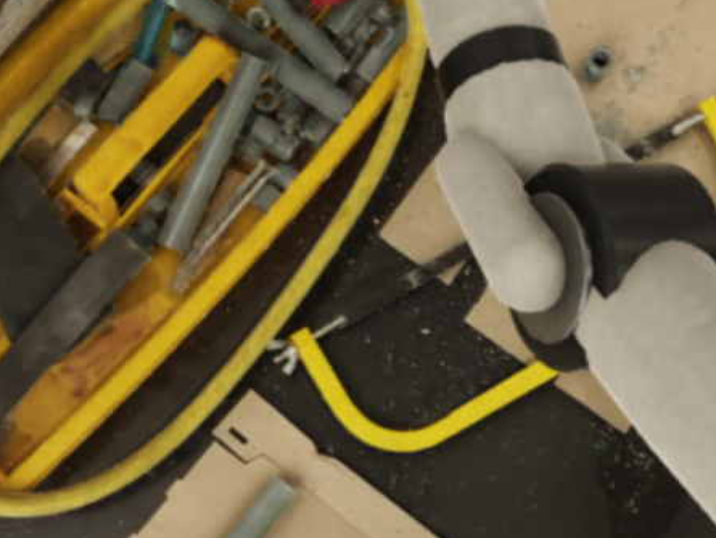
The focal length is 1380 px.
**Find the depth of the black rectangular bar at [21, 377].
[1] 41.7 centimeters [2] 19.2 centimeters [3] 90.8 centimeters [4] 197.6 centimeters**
[3]

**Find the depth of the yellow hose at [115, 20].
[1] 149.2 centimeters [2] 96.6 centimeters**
[2]

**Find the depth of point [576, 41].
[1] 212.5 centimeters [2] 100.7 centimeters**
[2]

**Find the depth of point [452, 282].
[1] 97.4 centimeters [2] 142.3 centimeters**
[1]

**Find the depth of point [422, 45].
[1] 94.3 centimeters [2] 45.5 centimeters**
[1]

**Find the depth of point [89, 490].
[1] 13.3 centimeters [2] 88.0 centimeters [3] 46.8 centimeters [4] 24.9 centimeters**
[2]

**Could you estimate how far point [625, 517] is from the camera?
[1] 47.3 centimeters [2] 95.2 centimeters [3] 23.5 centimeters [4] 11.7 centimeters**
[2]

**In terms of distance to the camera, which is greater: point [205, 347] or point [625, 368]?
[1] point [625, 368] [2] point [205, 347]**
[2]

